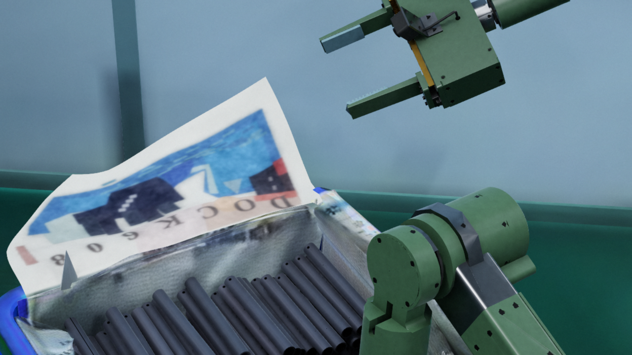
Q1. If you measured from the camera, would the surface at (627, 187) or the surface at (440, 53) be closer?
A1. the surface at (440, 53)

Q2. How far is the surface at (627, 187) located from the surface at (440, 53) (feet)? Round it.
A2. around 4 feet

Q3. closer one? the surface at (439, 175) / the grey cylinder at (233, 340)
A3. the grey cylinder at (233, 340)

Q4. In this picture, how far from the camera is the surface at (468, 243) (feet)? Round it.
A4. around 3 feet

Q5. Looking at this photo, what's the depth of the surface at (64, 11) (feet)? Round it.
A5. around 9 feet

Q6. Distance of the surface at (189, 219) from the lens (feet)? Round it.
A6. around 6 feet

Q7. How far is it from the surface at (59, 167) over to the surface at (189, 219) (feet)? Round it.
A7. around 3 feet

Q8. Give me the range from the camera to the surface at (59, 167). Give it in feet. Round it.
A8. around 9 feet

